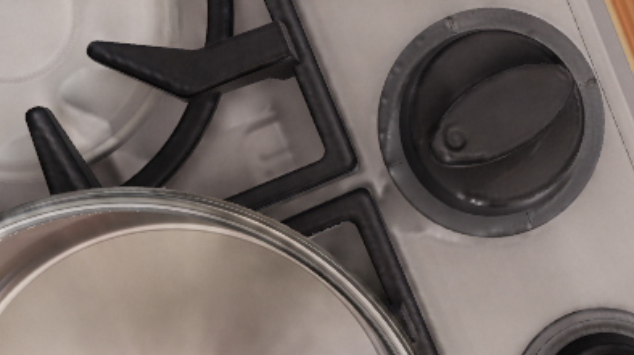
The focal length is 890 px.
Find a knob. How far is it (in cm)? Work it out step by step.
Pixel: (486, 146)
Edges: (492, 28), (492, 216)
Apparent span = 216 - 28 = 188 px
True span ≈ 4.6 cm
Depth = focal length × true span / apparent span = 890 × 4.6 / 188 = 21.8 cm
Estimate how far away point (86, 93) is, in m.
0.226
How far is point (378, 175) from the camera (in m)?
0.234
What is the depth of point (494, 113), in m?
0.211
